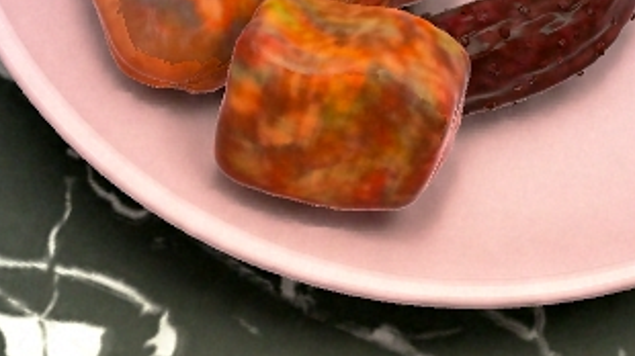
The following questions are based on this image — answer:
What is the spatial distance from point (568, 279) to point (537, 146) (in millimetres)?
41

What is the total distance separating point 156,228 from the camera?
0.638 m

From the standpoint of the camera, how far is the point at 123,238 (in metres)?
0.637

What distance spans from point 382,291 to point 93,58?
7.3cm

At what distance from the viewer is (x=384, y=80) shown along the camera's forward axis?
1.955 ft

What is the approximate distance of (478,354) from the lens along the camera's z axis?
2.061ft

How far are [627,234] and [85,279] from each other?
99 mm

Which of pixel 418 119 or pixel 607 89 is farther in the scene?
pixel 607 89

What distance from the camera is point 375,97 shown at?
597mm

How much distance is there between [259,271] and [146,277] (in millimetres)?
20

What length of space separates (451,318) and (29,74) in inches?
3.45

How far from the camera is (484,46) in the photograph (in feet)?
2.036

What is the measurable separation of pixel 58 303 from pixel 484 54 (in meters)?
0.089

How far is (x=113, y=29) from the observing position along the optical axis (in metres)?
0.623

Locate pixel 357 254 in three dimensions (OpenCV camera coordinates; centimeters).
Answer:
(0.7, 1.3, 61.2)

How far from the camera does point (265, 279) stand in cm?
63.4

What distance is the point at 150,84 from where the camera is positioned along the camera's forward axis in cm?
62.6

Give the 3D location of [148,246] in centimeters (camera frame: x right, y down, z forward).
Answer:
(-3.1, 1.2, 63.7)

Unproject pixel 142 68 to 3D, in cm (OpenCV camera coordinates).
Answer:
(-3.1, -1.9, 62.2)
